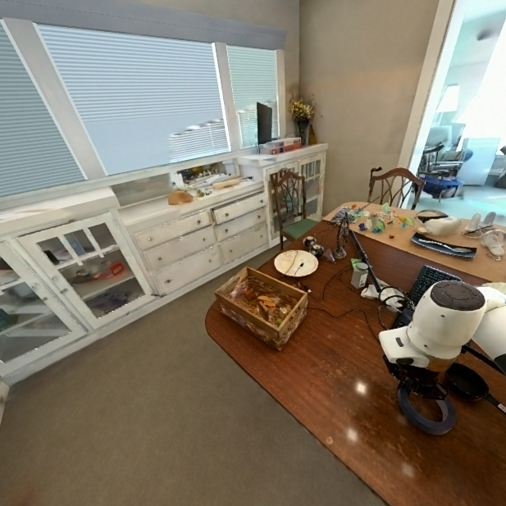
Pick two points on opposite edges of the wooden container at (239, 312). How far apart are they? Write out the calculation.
Physical span ≈ 32.3 cm
Edge pixels: (229, 279), (298, 325)
Apparent span = sqrt((298 - 229)^2 + (325 - 279)^2) = 83 px
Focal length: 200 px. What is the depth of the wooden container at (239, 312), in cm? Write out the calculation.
Distance = focal length * physical span / apparent span = 200 * 32.3 / 83 = 77.8 cm
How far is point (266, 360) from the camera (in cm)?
67.0
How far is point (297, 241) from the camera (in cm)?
127.4
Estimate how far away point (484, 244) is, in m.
1.043
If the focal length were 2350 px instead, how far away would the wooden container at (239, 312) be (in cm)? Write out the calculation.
Distance = focal length * physical span / apparent span = 2350 * 32.3 / 83 = 914.5 cm
